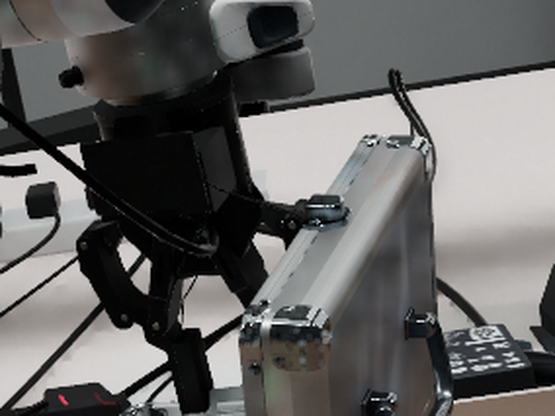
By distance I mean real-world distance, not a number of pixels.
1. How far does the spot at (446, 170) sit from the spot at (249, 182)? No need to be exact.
Around 0.8 metres.
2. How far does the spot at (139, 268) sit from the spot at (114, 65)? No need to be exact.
Around 0.8 metres.
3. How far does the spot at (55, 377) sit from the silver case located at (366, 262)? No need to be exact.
Around 0.7 metres.
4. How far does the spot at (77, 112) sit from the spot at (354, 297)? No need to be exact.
Around 1.5 metres.
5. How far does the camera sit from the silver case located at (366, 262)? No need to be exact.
It's about 1.0 metres away.
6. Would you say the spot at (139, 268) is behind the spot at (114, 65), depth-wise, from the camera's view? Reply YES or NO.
YES
